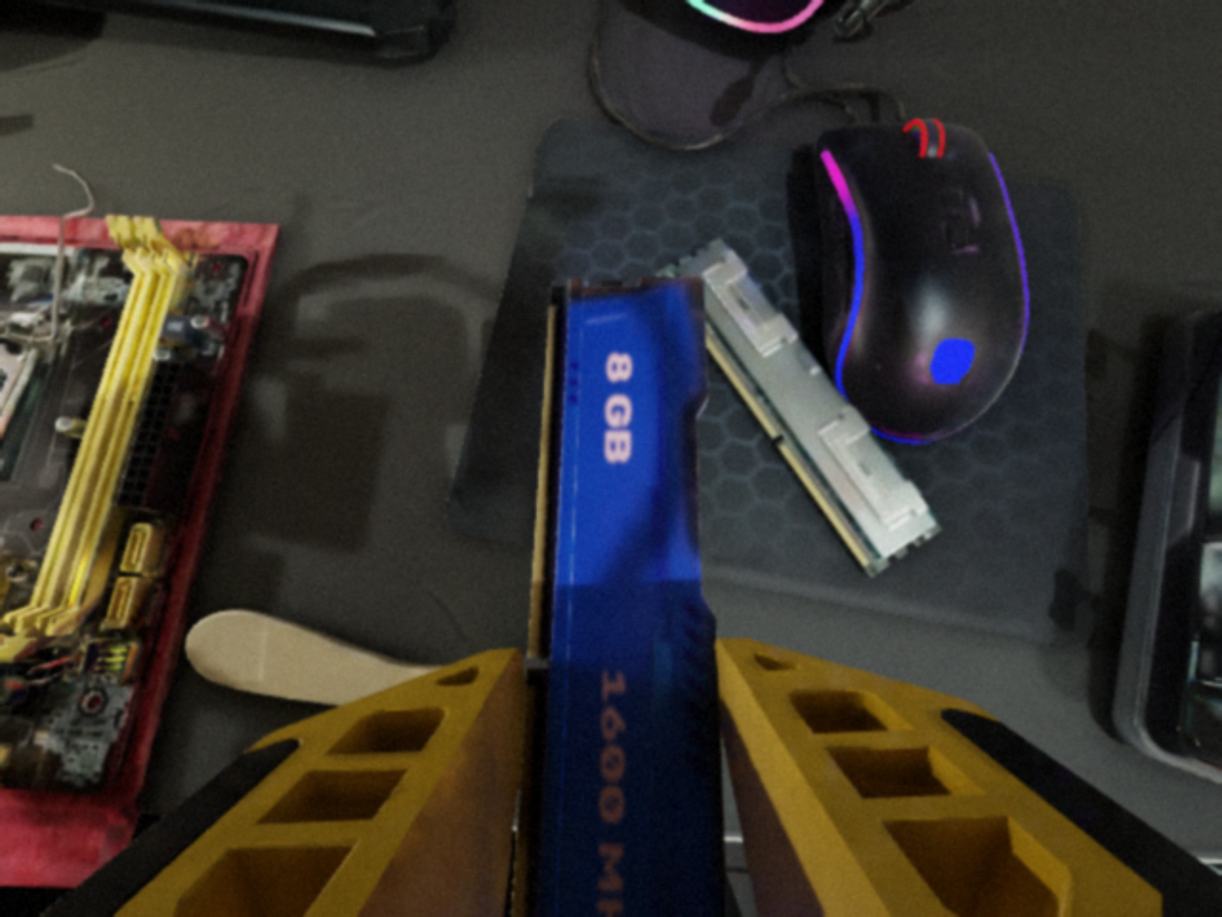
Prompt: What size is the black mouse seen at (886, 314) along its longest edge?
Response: 11.4 centimeters.

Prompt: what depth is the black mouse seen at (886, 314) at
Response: 17.4 centimeters.

